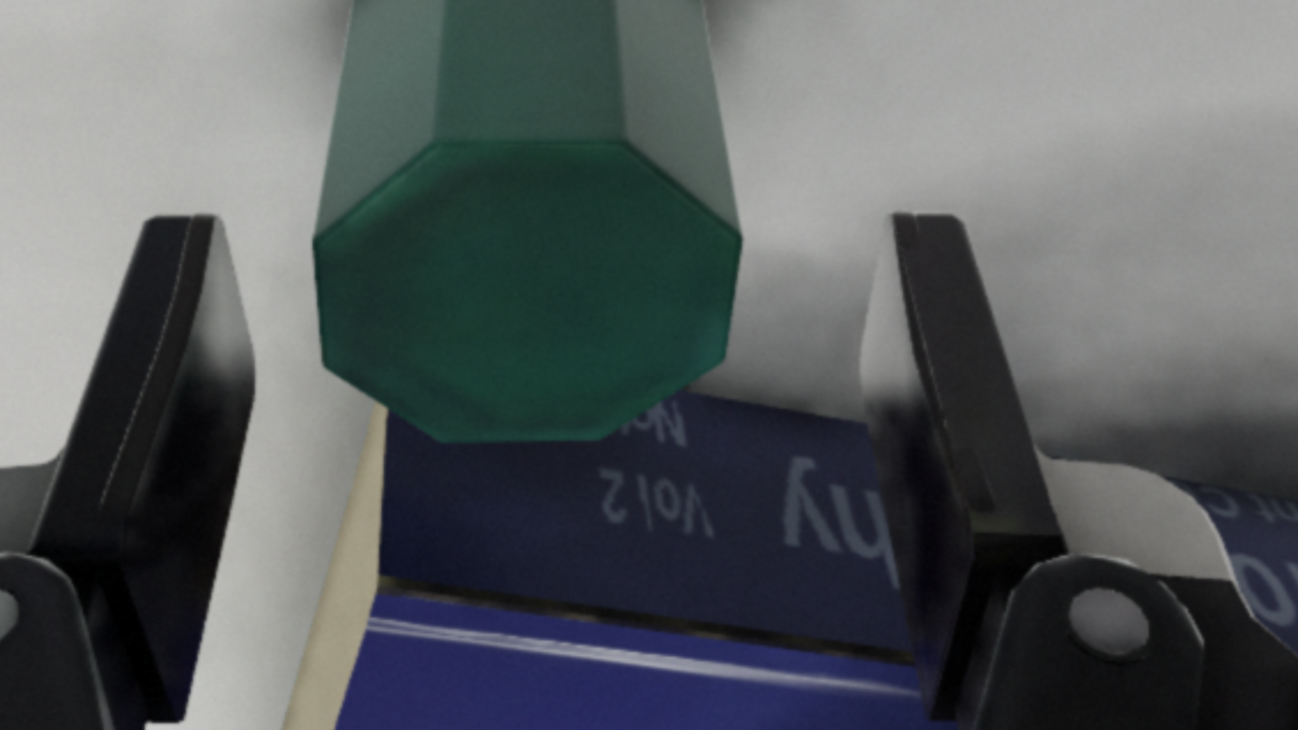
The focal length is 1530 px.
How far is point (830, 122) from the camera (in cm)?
17.5
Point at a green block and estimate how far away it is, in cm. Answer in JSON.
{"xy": [609, 242], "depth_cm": 13.2}
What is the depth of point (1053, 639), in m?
0.09
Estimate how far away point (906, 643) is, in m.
0.17
